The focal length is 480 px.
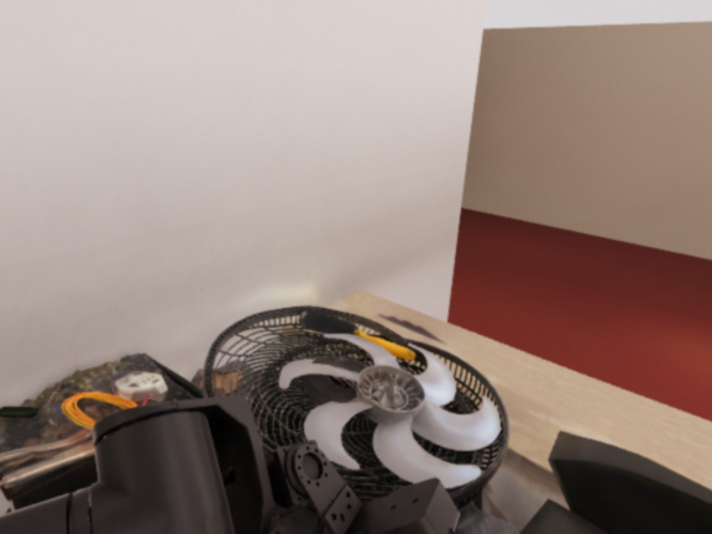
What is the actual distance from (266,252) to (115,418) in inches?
34.10

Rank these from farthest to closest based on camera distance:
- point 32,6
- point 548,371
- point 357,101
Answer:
point 357,101 → point 548,371 → point 32,6

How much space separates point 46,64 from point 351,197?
79.5 centimetres

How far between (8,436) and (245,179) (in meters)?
0.638

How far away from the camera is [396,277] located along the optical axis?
165.3 cm

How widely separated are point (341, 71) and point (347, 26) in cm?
10.3

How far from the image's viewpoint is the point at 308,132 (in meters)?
1.165

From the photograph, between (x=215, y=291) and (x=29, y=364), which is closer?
(x=29, y=364)

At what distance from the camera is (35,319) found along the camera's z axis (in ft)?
2.644

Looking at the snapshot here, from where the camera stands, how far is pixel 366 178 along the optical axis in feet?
4.544

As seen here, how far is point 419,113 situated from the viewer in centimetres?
149.3

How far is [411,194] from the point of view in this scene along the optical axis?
5.191 feet

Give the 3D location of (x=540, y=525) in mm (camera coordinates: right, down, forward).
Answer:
(229, 322, 597)

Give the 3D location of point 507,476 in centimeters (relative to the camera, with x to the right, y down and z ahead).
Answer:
(28.5, 39.5, 90.6)

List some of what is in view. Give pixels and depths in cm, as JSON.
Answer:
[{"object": "black fan grille", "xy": [322, 386], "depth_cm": 85.2}, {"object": "fan blades", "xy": [403, 411], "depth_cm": 80.4}]

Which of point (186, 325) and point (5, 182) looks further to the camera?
point (186, 325)

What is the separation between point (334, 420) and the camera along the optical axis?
0.758 meters

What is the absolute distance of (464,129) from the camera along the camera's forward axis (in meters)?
1.724
